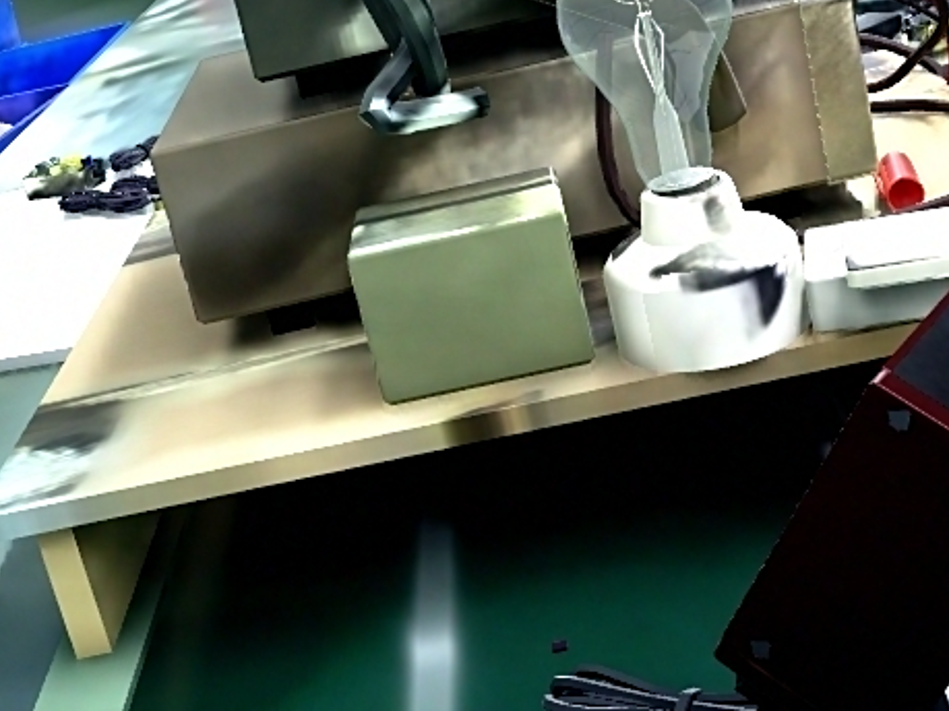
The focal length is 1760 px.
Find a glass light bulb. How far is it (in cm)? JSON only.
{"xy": [613, 1], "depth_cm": 67.2}
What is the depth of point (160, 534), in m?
0.88
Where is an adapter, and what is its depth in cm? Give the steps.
Pixel: (52, 184)
Edges: (22, 183), (103, 166)
Span in pixels = √((103 - 22)² + (183 - 166)²) = 83 px
Real span ≈ 7.5 cm
Depth = focal length · real span / span in pixels = 1760 · 7.5 / 83 = 159.0 cm
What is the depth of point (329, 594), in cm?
78.7
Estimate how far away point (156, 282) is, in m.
1.01
